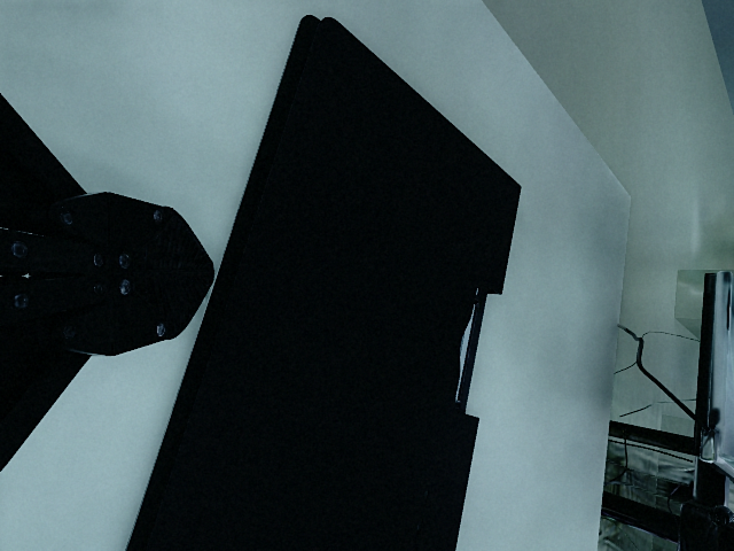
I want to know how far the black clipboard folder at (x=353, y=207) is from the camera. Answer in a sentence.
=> The camera's distance to the black clipboard folder at (x=353, y=207) comes out to 264 millimeters.
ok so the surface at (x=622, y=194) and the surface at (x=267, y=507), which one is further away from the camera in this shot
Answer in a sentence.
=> For the surface at (x=622, y=194) versus the surface at (x=267, y=507), the deeper object is the surface at (x=622, y=194).
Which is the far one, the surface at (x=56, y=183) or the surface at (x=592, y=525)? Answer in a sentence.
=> Out of the surface at (x=56, y=183) and the surface at (x=592, y=525), the one further from the camera is the surface at (x=592, y=525).
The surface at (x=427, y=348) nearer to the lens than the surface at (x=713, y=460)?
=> Yep
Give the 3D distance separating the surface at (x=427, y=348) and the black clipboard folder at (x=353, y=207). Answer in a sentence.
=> The direct distance between the surface at (x=427, y=348) and the black clipboard folder at (x=353, y=207) works out to 120 millimeters.
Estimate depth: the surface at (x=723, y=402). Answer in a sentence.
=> The distance from the camera to the surface at (x=723, y=402) is 478 millimeters.
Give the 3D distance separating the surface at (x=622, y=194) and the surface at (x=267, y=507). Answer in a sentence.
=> The distance separating the surface at (x=622, y=194) and the surface at (x=267, y=507) is roughly 670 millimeters.
